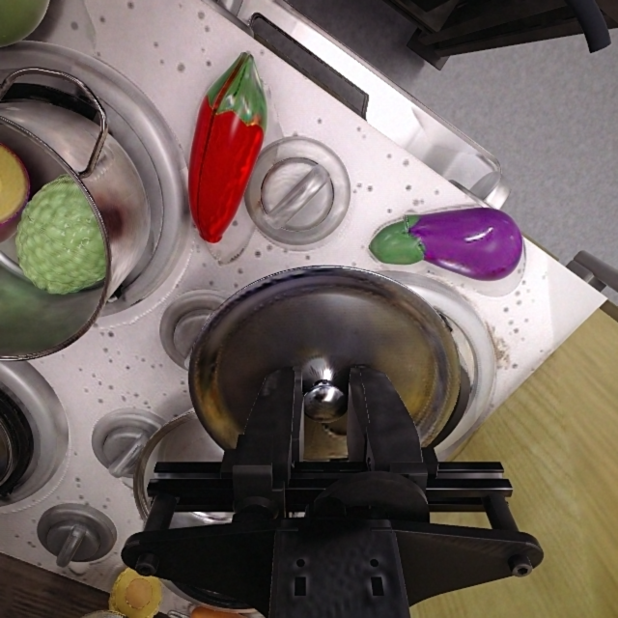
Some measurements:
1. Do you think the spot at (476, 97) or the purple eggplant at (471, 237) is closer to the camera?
the purple eggplant at (471, 237)
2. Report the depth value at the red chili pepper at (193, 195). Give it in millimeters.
222 millimeters
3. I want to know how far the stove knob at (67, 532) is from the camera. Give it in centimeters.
32.8 centimeters
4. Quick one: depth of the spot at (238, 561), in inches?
4.7 inches
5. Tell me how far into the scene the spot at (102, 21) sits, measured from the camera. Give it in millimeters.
212 millimeters
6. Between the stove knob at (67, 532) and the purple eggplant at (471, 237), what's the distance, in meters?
0.319 meters
